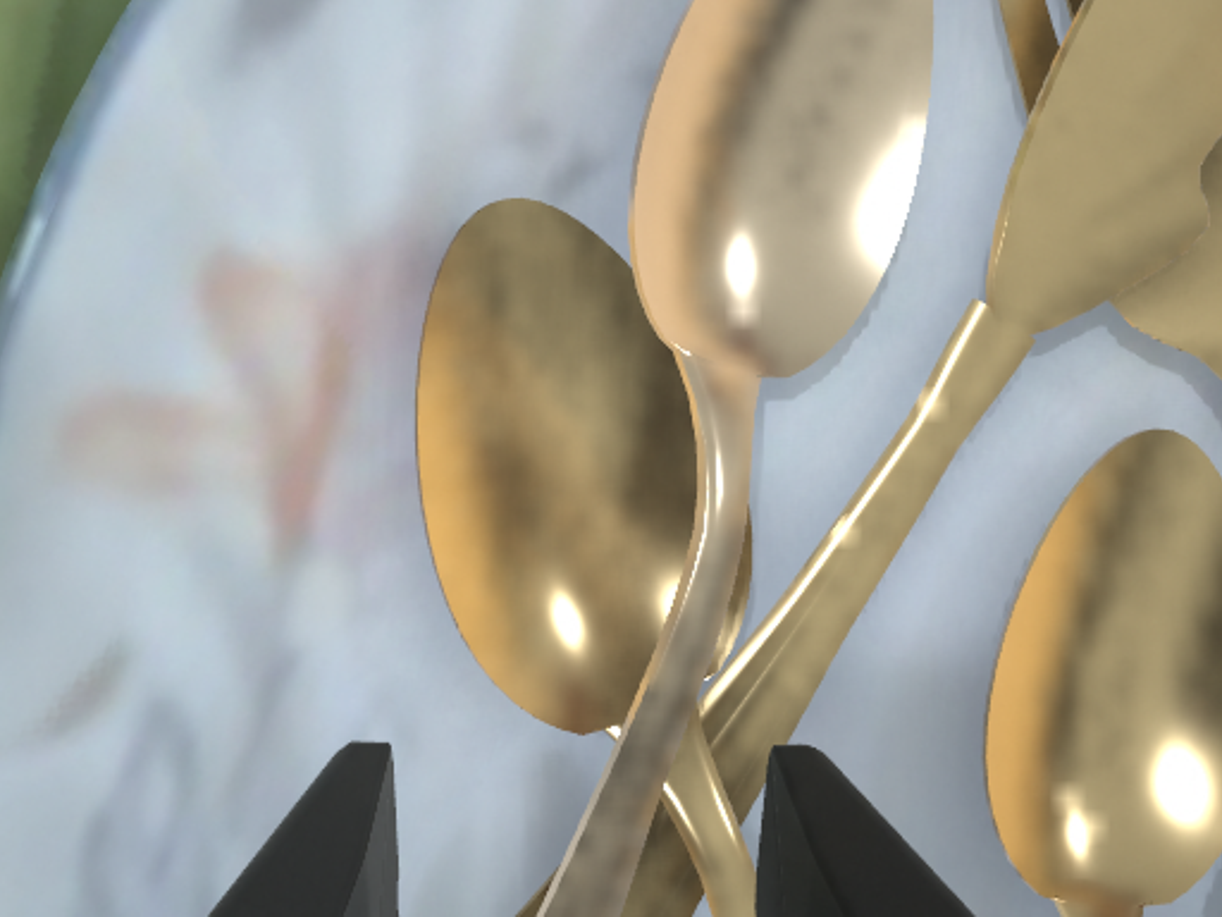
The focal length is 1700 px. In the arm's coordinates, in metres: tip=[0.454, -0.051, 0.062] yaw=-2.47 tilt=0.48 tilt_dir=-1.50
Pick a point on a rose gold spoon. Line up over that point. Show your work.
Rose gold spoon: pixel (772, 216)
Going straight down, the gripper lands at: (382, 586)
Error right in the image ≈ 0.041 m
Error up in the image ≈ 0.037 m
Image right, in the arm's axes = (cos(yaw), sin(yaw)) = (cos(-2.47), sin(-2.47)) = (-0.783, -0.622)
Image up, in the arm's axes = (-sin(yaw), cos(yaw)) = (0.622, -0.783)
Move = error right × image right + error up × image up = 0.041 × (-0.783, -0.622) + 0.037 × (0.622, -0.783) = (-0.009, -0.054) m
Target = tip + move = (0.454, -0.051) + (-0.009, -0.054) = (0.445, -0.105) m
Distance to move = √((-0.009)² + (-0.054)²) = 0.055 m
Lined up already (within 0.02 m)? 0.055 ≥ 0.02, so no
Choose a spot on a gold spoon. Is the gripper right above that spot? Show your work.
Gold spoon: pixel (1146, 746)
Going straight down, the gripper lands at: (382, 586)
Error right in the image ≈ 0.091 m
Error up in the image ≈ -0.024 m
Image right, in the arm's axes = (cos(yaw), sin(yaw)) = (cos(-2.47), sin(-2.47)) = (-0.783, -0.622)
Image up, in the arm's axes = (-sin(yaw), cos(yaw)) = (0.622, -0.783)
Move = error right × image right + error up × image up = 0.091 × (-0.783, -0.622) + (-0.024) × (0.622, -0.783) = (-0.086, -0.038) m
Target = tip + move = (0.454, -0.051) + (-0.086, -0.038) = (0.368, -0.089) m
Distance to move = √((-0.086)² + (-0.038)²) = 0.094 m
Lined up (within 0.02 m)? 0.094 ≥ 0.02, so no
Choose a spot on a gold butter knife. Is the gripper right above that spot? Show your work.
Gold butter knife: pixel (1111, 70)
Going straight down, the gripper lands at: (382, 586)
Error right in the image ≈ 0.075 m
Error up in the image ≈ 0.053 m
Image right, in the arm's axes = (cos(yaw), sin(yaw)) = (cos(-2.47), sin(-2.47)) = (-0.783, -0.622)
Image up, in the arm's axes = (-sin(yaw), cos(yaw)) = (0.622, -0.783)
Move = error right × image right + error up × image up = 0.075 × (-0.783, -0.622) + 0.053 × (0.622, -0.783) = (-0.026, -0.088) m
Target = tip + move = (0.454, -0.051) + (-0.026, -0.088) = (0.428, -0.139) m
Distance to move = √((-0.026)² + (-0.088)²) = 0.092 m
Lined up (within 0.02 m)? 0.092 ≥ 0.02, so no
